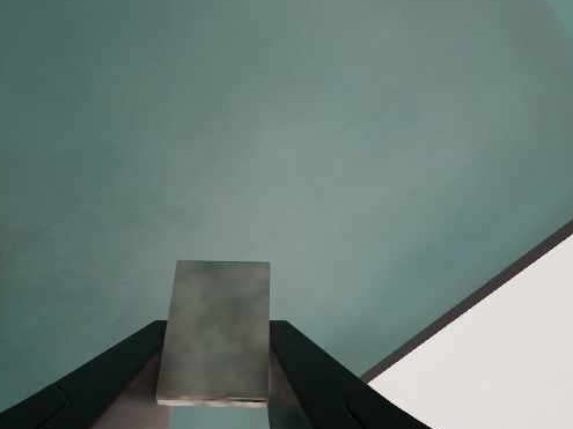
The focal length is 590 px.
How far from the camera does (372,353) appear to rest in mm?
355

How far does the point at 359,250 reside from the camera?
304 mm

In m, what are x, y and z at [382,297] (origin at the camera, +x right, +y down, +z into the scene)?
(0.053, 0.047, 0.328)

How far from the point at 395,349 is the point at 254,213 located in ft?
0.47

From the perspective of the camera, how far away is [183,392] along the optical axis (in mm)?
94

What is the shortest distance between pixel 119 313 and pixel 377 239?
5.40 inches

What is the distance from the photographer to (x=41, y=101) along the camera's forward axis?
0.739 ft

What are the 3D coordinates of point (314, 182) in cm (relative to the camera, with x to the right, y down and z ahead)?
(1.2, -1.4, 27.4)

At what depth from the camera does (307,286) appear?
311 millimetres

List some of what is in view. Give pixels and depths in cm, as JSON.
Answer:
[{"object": "bracket", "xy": [237, 305], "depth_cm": 10.8}]

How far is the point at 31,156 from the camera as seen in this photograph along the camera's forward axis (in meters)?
0.24

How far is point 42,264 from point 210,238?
0.259 feet

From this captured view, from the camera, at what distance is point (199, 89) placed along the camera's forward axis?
9.32 inches

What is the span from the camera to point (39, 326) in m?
0.29
